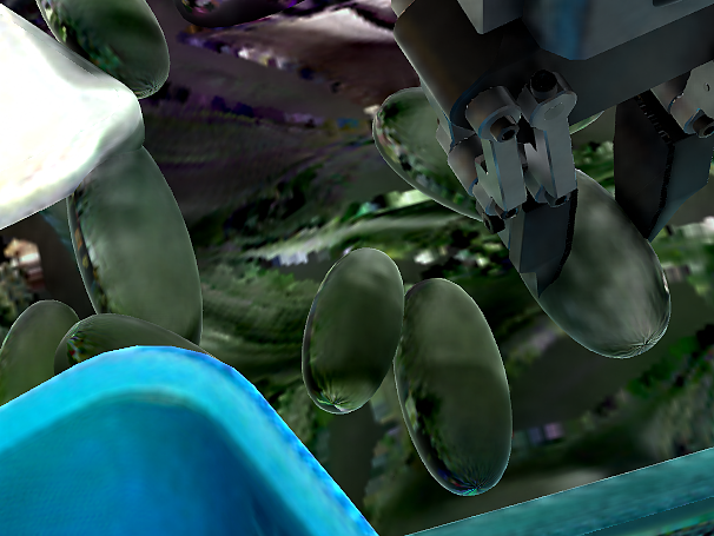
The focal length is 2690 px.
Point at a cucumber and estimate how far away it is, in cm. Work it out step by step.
Pixel: (614, 275)
Edge pixels: (545, 312), (641, 235)
Size in pixels = sqrt((641 - 545)^2 + (312 - 235)^2) = 123 px
Real size ≈ 2.9 cm
Distance from the camera = focal length * real size / size in pixels = 2690 * 2.9 / 123 = 63.4 cm
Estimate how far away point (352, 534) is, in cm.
53.6
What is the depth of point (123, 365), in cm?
57.0
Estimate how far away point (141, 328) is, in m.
0.693
